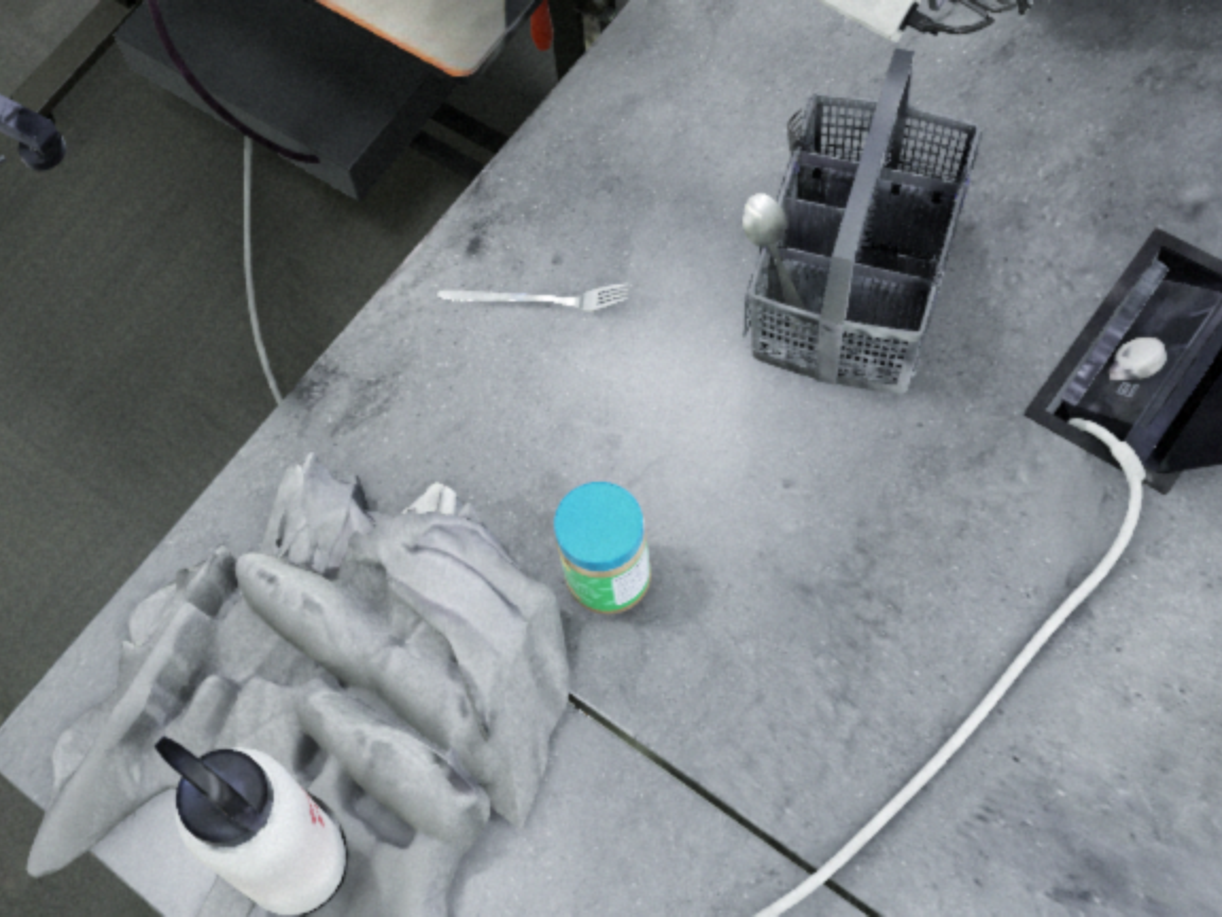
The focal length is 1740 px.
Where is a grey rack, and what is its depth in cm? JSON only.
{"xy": [909, 215], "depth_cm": 156.3}
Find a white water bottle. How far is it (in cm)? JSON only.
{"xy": [304, 833], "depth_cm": 131.5}
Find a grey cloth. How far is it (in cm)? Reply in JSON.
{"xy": [457, 722], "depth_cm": 141.3}
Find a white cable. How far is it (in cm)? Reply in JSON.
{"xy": [1123, 455], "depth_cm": 147.4}
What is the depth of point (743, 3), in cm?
175.9
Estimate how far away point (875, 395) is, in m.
1.559
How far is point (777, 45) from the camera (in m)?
1.731
